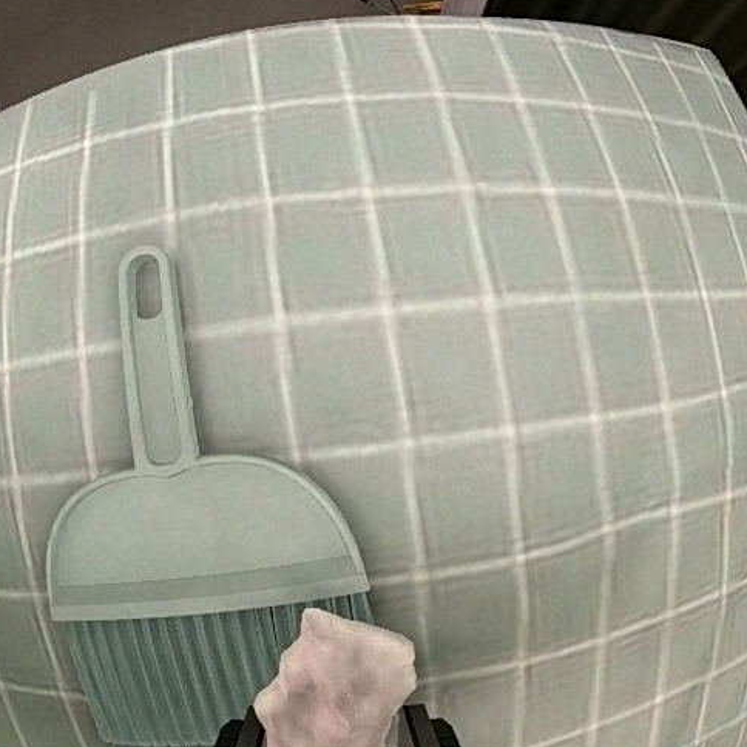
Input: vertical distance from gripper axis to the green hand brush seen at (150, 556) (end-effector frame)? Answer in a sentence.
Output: Shift 47mm up to line up.
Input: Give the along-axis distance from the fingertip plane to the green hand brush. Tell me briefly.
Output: Roughly 35mm.
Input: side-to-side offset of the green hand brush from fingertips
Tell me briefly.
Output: Roughly 65mm to the left for the green hand brush.
